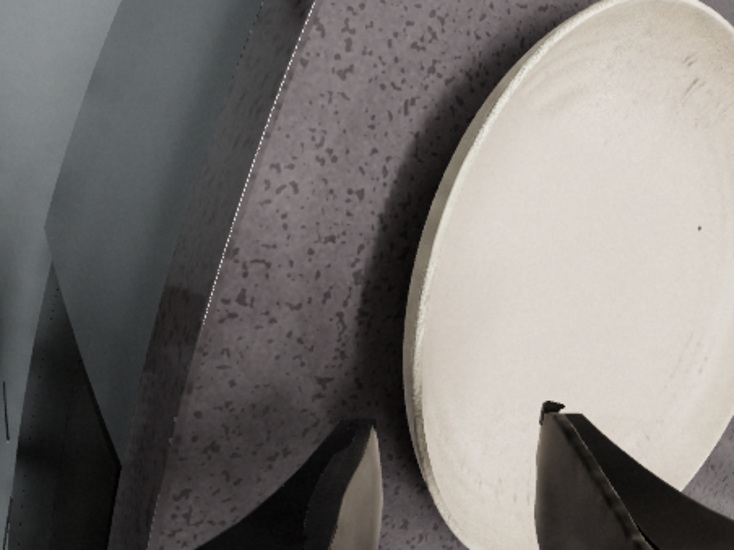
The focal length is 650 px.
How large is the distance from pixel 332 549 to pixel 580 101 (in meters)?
0.157

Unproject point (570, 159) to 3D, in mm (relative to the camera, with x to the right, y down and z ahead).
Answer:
(62, -36, 191)

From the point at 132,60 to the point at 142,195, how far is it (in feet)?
0.710

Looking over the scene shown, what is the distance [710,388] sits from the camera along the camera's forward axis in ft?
0.822

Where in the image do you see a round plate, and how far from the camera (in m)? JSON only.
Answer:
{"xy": [591, 266], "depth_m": 0.208}

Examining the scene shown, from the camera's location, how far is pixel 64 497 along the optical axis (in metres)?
0.338

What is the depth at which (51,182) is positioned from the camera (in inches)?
32.57

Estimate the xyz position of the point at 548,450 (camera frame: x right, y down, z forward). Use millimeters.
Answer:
(31, 31, 107)

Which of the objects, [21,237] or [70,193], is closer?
[70,193]

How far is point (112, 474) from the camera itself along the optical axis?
25.2cm

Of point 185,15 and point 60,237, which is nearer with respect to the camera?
point 185,15

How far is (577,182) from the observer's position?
0.195 metres

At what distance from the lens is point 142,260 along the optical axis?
281 mm

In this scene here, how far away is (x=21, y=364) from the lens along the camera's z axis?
85.7 centimetres

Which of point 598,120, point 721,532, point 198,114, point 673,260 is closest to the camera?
point 721,532

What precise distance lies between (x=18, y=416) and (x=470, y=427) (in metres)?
0.890

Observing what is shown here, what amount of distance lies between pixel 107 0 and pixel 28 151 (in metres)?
0.232

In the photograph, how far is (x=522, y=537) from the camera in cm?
20.0
